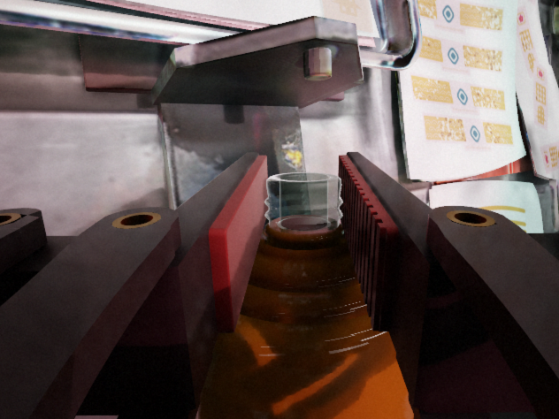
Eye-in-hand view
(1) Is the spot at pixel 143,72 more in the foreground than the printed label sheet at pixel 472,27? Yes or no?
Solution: Yes.
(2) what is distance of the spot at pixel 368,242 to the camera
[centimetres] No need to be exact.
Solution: 7 centimetres.
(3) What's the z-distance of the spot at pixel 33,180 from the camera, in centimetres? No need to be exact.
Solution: 20 centimetres.
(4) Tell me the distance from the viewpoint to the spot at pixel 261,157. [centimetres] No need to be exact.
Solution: 12 centimetres.
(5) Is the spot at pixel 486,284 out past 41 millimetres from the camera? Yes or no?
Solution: No.
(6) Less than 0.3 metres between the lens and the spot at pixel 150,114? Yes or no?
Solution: Yes.
